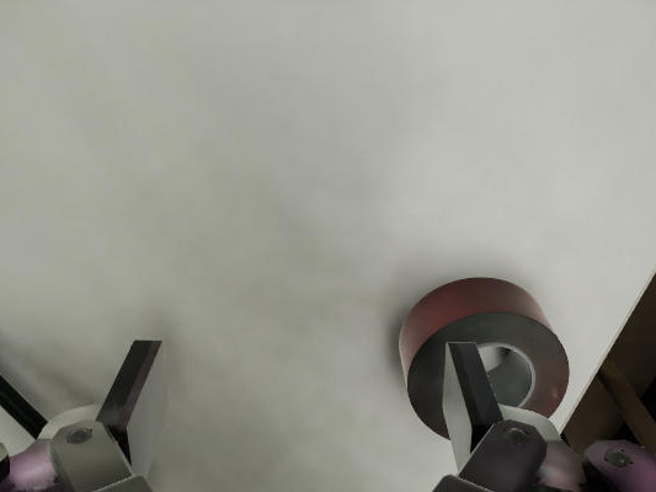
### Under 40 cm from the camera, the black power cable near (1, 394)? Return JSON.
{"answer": true}

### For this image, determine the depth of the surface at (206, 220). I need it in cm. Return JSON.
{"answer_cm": 23.6}

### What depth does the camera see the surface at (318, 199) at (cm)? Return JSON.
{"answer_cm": 23.3}

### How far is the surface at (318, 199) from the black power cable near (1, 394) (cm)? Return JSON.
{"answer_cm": 12.2}

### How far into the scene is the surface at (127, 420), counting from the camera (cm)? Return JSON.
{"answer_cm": 15.6}

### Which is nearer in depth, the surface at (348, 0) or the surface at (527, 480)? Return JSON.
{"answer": "surface at (527, 480)"}

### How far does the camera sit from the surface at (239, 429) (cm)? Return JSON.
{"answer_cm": 27.1}

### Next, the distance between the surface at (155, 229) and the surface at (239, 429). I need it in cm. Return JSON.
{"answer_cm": 8.4}

